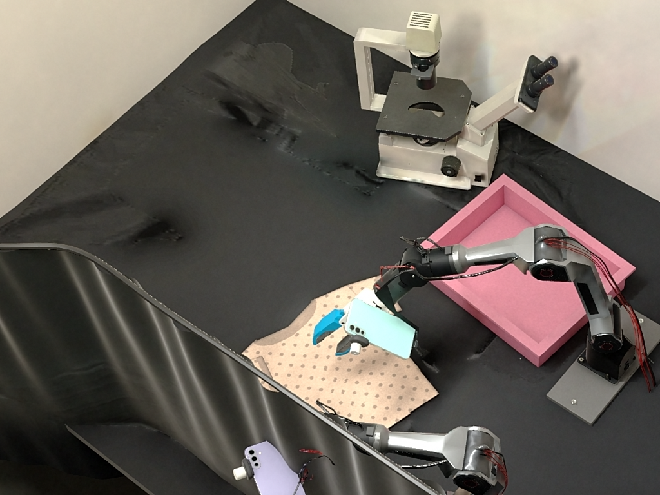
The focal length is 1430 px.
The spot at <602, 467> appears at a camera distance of 2.85 m.
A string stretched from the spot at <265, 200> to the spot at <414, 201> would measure 0.35 m.
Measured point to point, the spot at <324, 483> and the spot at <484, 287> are 0.77 m apart.
